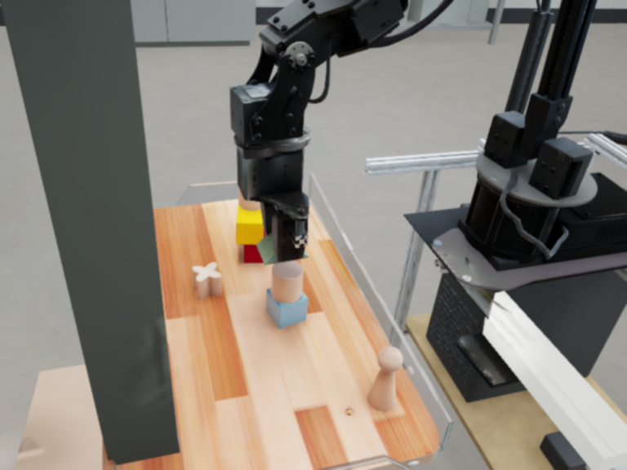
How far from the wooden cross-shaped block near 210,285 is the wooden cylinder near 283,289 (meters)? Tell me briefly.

Straight line: 0.089 m.

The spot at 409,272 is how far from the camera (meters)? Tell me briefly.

1.002 m or so.

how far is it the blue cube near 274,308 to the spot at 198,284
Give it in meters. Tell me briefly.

Looks like 0.080 m.

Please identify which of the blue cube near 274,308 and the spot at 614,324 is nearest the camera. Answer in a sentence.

The blue cube near 274,308 is closer.

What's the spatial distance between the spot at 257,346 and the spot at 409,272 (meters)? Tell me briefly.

Estimated: 0.537 m.

